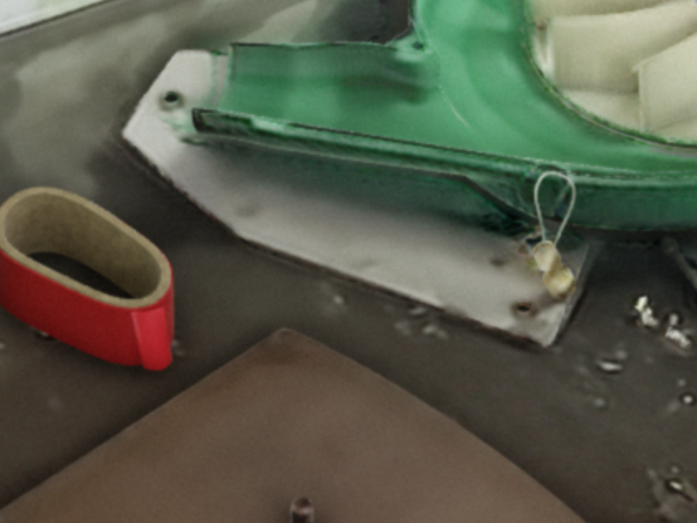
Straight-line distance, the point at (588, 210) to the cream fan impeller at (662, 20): 0.08 m.
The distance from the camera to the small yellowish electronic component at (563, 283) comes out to 1.50 m.
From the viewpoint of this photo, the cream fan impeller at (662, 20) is 1.54 m away.
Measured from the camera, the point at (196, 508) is 1.43 m away.
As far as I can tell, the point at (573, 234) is 1.54 m from the camera.
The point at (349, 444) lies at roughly 1.45 m from the camera.
